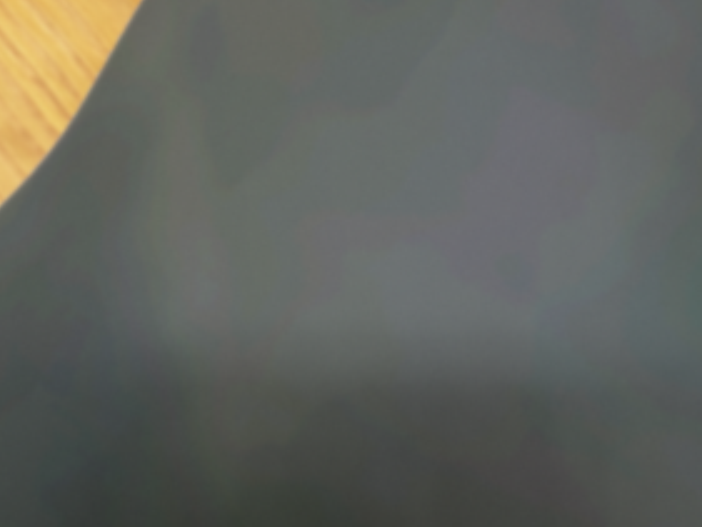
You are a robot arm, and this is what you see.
Would you say the surface at <71, 433> lies more than 9 inches from where the camera is? Write 1 for yes and 0 for no. -> 0
I'd like the distance from the camera to the surface at <380, 63>. Roughly is fine. -> about 5 inches
Tell me the distance between the surface at <455, 468> and the surface at <380, 63>. Roughly is fine. -> about 2 inches
So how far away from us is the surface at <393, 428> in this picture? Roughly is fine. -> about 4 inches
Range to the surface at <336, 330>? Roughly is fine. -> about 4 inches
Camera distance of the surface at <243, 513>? Roughly is fine. -> about 4 inches
How far would I have to move to get from the surface at <513, 340> to the surface at <71, 433> in a straight line? Roughly is fine. -> about 2 inches
